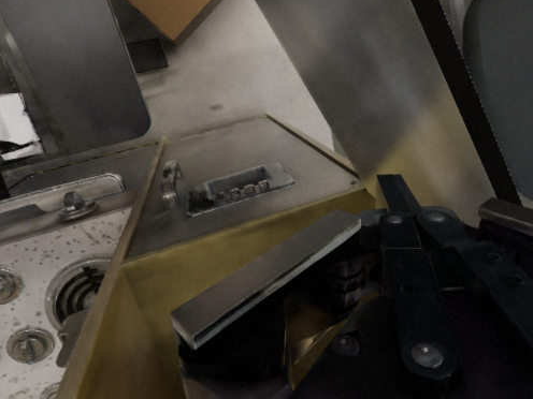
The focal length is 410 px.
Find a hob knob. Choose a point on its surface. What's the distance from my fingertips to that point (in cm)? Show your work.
Where the fingertips would meet: at (387, 191), depth ≈ 17.2 cm
Hob knob: at (32, 345), depth ≈ 53.3 cm
Forward = object depth - fingertip depth = 53.3 - 17.2 = 36.1 cm
Right of the fingertips ≈ -40.9 cm
Down from the fingertips ≈ 21.5 cm
Total distance = √(forward² + right² + down²) = √(36.1² + (-40.9)² + 21.5²) = 58.6 cm
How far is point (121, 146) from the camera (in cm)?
103.0
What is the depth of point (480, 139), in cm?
15.0
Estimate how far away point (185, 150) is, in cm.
86.7
